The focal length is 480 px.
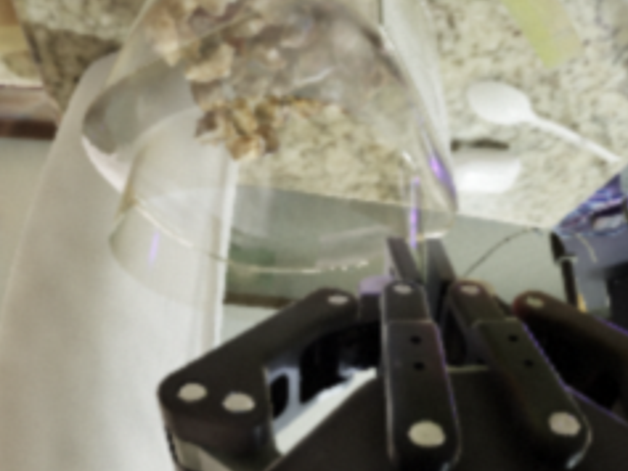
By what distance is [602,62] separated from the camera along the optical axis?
10.46 inches

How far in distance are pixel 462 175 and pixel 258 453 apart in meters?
0.319

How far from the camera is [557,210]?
0.440 metres

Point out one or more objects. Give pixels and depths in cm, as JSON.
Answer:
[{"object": "clear jar", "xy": [321, 67], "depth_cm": 11.6}, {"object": "white spoon", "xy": [520, 109], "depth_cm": 30.2}]

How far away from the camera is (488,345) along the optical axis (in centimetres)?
9.6

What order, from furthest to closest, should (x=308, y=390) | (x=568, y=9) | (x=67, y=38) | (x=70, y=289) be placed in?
(x=67, y=38) > (x=568, y=9) > (x=70, y=289) > (x=308, y=390)

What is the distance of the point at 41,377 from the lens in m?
0.184

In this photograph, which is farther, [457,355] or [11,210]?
[11,210]

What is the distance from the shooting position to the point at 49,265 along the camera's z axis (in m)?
0.209

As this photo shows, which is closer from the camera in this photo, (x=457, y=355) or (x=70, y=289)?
(x=457, y=355)

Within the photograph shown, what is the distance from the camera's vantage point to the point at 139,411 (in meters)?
0.198

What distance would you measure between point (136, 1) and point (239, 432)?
25.8 centimetres

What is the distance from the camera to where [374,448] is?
7.7 centimetres

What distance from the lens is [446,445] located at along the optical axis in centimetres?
6.9

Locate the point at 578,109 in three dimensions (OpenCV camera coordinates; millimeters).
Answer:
(198, -96, 310)

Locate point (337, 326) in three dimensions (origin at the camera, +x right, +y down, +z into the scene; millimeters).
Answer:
(6, 22, 115)

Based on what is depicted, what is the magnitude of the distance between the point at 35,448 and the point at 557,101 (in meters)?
0.381

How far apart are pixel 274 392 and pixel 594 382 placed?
0.292 ft
